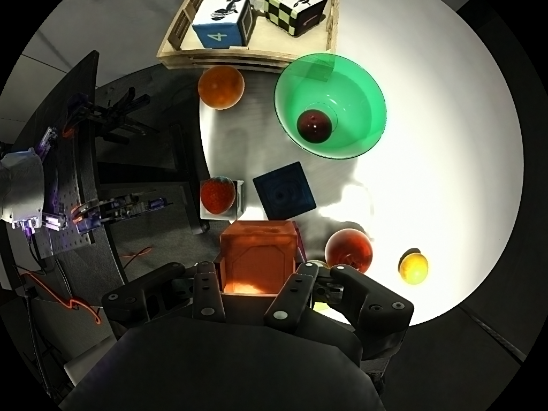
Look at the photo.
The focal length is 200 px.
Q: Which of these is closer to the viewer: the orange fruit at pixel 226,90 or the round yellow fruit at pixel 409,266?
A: The orange fruit.
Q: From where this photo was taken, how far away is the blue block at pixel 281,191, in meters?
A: The camera is 0.217m from the blue block at pixel 281,191.
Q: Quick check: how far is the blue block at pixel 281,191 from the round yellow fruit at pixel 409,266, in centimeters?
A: My estimate is 27.8cm.
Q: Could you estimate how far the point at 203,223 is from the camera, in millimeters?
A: About 1036mm.
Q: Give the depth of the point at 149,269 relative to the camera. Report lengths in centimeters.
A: 114.0cm from the camera.
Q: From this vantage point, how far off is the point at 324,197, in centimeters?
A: 32.3cm.
